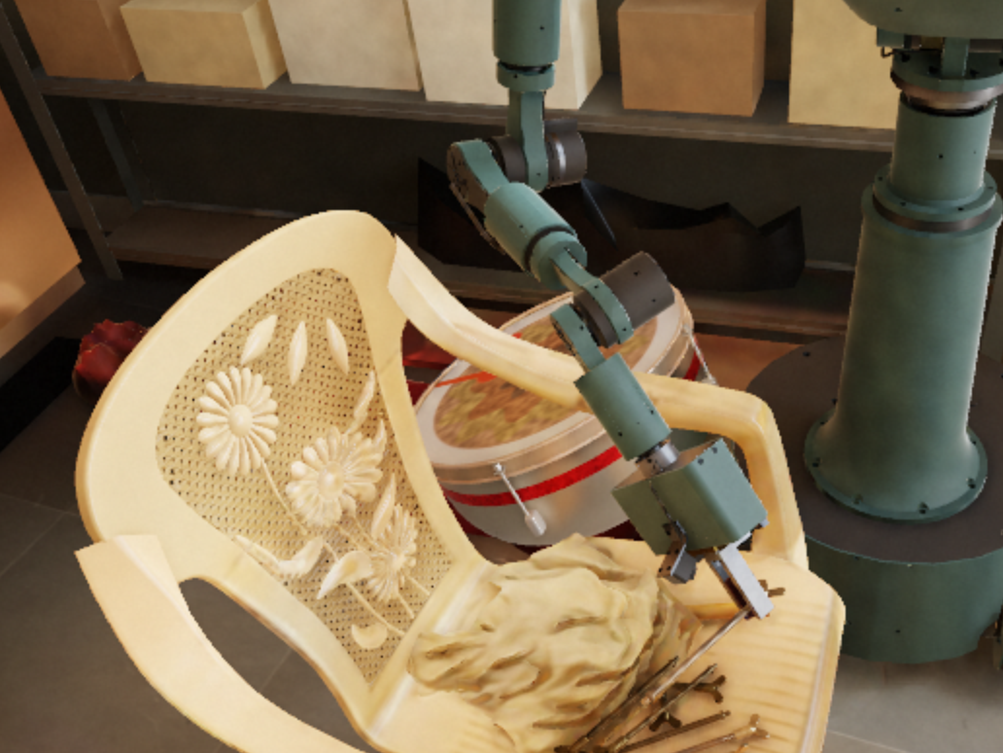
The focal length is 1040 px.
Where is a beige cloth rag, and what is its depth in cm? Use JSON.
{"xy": [541, 643], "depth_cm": 106.7}
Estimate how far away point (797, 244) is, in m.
2.093
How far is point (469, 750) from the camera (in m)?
1.015
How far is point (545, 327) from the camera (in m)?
1.726
